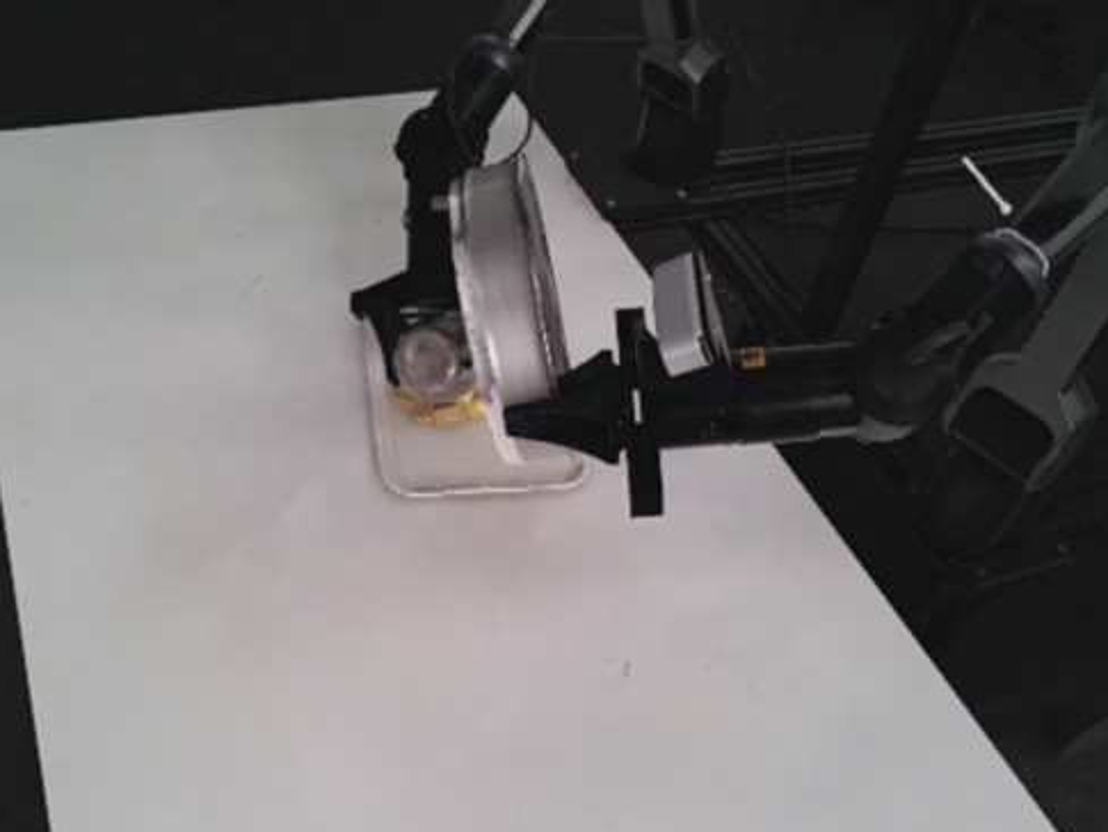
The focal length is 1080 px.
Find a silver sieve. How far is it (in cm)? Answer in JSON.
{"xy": [528, 318], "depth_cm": 63.4}
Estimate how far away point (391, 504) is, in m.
0.954
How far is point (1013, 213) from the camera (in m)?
1.424
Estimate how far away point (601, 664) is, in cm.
87.1
